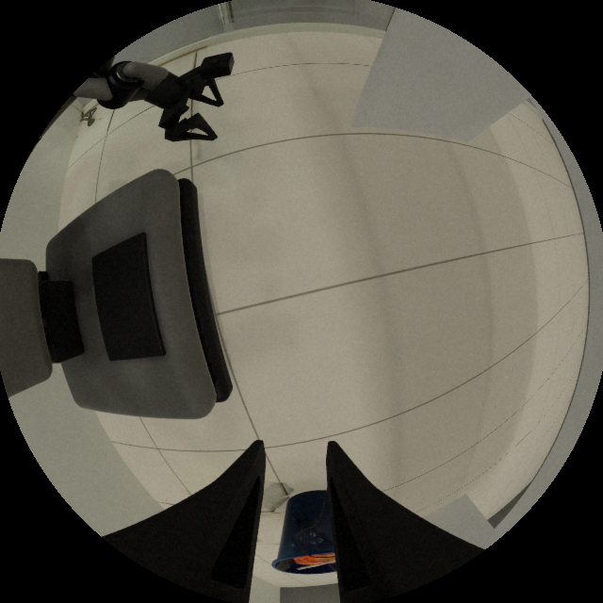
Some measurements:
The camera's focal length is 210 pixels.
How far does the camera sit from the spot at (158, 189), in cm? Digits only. 26.7
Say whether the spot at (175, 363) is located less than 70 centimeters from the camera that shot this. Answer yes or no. yes
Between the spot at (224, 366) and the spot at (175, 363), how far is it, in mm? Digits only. 135
